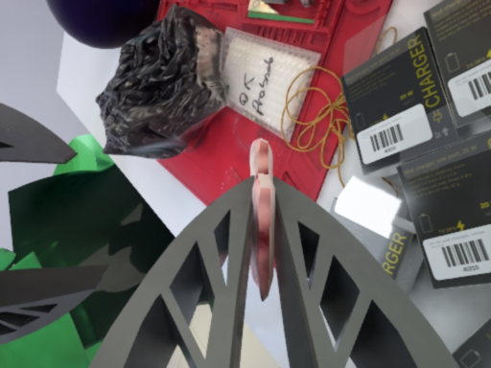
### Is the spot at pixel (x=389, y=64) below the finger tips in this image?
no

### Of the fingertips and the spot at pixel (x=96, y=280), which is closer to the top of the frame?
the fingertips

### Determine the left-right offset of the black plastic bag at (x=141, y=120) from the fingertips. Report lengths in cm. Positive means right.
-13.1

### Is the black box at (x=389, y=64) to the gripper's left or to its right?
right

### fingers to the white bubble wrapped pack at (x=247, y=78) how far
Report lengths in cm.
36.3

